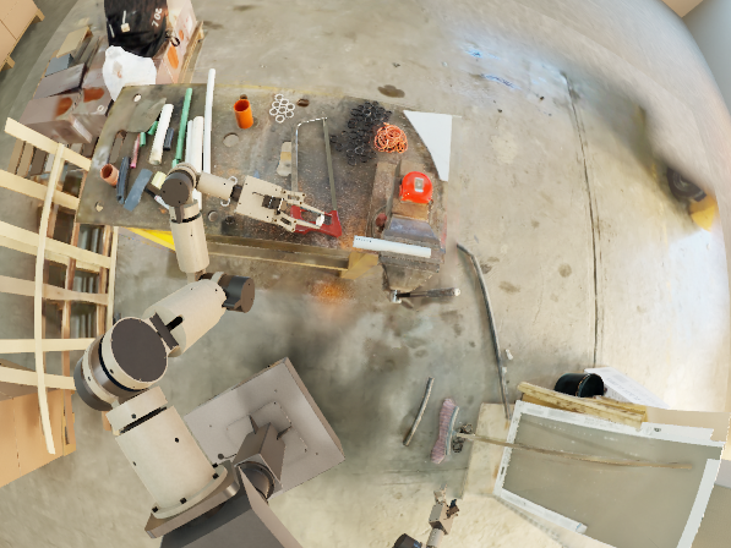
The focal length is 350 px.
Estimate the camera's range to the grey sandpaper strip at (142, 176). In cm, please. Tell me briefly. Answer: Maybe 87.3 centimeters.
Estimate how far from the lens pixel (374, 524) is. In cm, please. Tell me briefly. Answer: I'd say 155.0 centimeters.
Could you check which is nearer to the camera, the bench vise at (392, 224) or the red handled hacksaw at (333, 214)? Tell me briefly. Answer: That would be the bench vise.
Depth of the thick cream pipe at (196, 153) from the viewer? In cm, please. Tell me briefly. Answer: About 88.1 centimeters from the camera.
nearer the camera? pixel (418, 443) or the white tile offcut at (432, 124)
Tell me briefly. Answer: Should be the white tile offcut at (432, 124).
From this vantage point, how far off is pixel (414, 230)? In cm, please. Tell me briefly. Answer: I'd estimate 80.7 centimeters.
